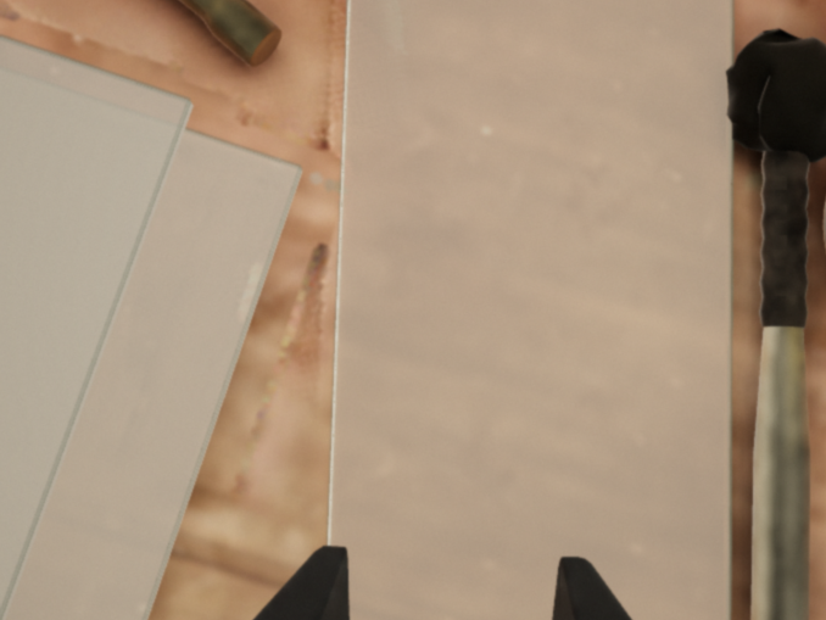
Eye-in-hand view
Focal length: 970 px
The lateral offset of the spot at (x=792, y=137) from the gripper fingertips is 6.3 centimeters right.
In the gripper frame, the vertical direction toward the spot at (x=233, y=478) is down.
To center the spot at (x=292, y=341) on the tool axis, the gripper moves 3.6 centimeters left and 1.9 centimeters down.
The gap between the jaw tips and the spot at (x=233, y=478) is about 9.6 centimeters.
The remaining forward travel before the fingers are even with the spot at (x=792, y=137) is 10.5 centimeters.
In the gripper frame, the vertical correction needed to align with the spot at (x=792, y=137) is 1.9 centimeters up.
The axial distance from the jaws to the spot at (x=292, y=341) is 8.9 centimeters.
